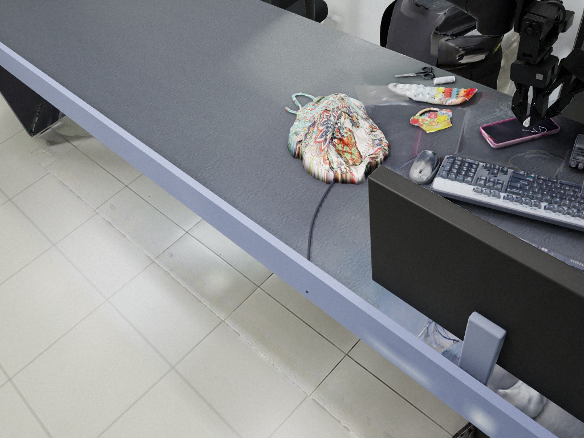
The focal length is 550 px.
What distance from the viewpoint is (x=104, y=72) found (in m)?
1.842

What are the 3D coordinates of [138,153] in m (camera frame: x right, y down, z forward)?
(-0.405, -0.173, 1.443)

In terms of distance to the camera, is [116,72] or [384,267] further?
[116,72]

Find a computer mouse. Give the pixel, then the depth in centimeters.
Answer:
[417, 173], 133.3 centimeters

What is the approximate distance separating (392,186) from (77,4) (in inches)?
74.33

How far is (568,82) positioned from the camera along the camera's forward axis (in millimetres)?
1728

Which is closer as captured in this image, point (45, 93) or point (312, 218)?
point (312, 218)

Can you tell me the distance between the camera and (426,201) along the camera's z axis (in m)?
0.773

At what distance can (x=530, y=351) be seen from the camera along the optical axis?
0.801 m

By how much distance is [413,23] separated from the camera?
1.798 metres

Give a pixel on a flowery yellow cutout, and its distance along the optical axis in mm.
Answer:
[443, 117], 1472 mm

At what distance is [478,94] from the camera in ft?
4.975

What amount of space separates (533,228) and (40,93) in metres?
1.581

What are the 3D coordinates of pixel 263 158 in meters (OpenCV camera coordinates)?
(-0.076, -0.164, 1.472)

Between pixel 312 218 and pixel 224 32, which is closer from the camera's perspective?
pixel 312 218

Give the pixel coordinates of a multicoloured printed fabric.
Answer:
[330, 147]

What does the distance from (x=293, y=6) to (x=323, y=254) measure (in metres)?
1.728

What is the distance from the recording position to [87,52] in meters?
1.938

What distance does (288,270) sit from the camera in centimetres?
118.2

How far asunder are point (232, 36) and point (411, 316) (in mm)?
1205
